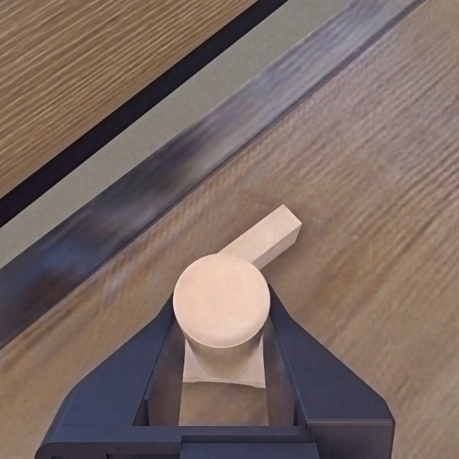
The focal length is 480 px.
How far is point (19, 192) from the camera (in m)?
0.15
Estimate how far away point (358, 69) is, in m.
0.34
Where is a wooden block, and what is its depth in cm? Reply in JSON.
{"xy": [254, 242], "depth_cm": 25.3}
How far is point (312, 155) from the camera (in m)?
0.31
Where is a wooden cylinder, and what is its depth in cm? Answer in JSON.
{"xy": [214, 328], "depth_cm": 14.5}
